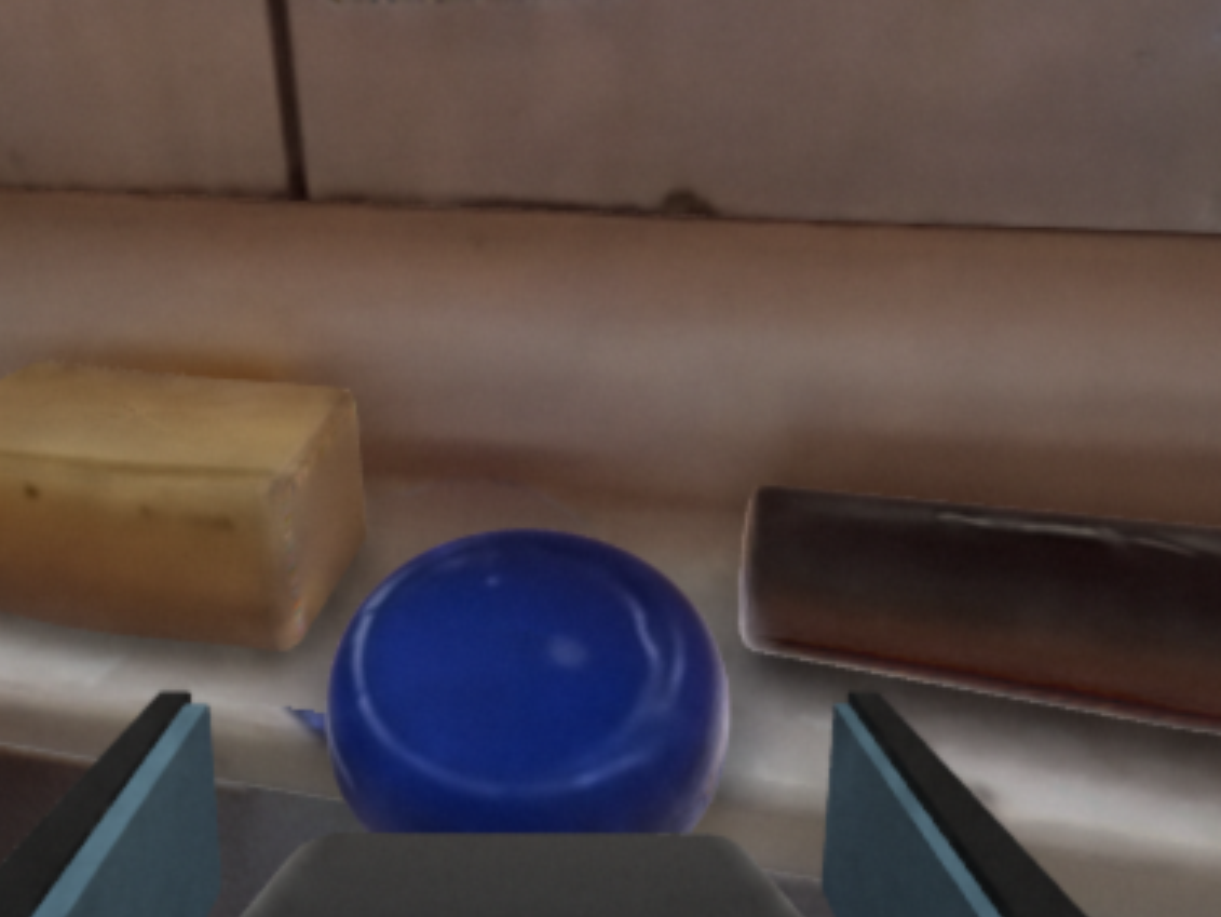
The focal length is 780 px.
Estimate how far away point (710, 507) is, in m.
0.215
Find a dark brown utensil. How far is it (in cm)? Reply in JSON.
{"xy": [1012, 575], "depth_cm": 14.6}
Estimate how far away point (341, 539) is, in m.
0.189
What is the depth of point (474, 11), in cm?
20.3
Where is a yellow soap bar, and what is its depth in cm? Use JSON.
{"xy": [63, 526], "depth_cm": 16.5}
